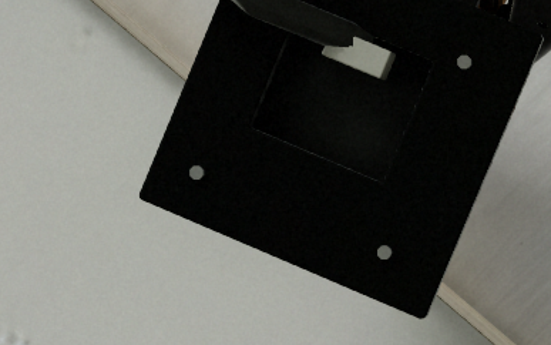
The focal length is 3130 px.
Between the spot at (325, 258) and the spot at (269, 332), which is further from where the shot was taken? The spot at (269, 332).
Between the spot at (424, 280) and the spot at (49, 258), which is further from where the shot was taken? The spot at (49, 258).
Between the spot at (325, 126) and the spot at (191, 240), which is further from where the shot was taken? The spot at (191, 240).
